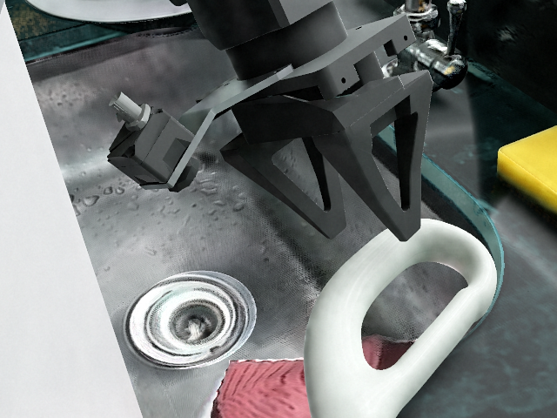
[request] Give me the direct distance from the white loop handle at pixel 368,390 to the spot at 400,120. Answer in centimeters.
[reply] 13 cm
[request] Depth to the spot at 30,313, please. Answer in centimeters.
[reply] 17 cm
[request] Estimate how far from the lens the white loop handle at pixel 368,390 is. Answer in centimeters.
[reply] 30 cm
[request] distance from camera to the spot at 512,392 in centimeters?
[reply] 33 cm
